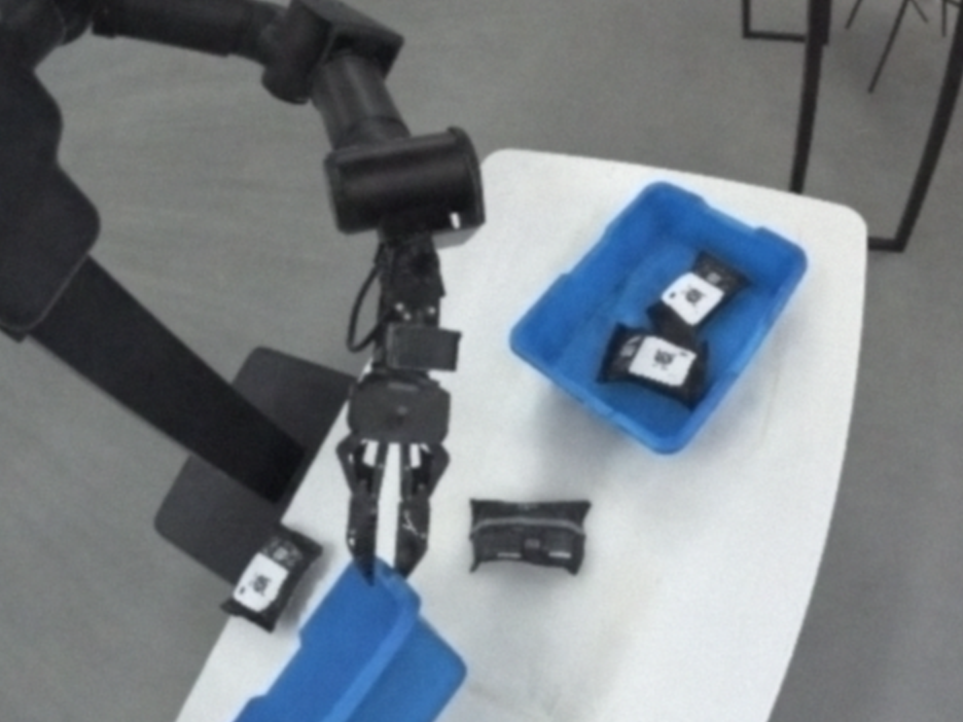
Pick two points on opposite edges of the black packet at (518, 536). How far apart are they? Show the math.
Real size ≈ 12.6 cm
Edges: (469, 535), (586, 538)
Size in pixels = √((586 - 469)² + (538 - 535)²) = 117 px
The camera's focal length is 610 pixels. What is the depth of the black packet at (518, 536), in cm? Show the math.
Distance from the camera = focal length × real size / size in pixels = 610 × 12.6 / 117 = 65.7 cm
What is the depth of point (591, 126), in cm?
201.6
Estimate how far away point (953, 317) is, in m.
1.220
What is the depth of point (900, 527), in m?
1.059
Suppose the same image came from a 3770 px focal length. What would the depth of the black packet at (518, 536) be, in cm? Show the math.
Distance from the camera = focal length × real size / size in pixels = 3770 × 12.6 / 117 = 406.0 cm
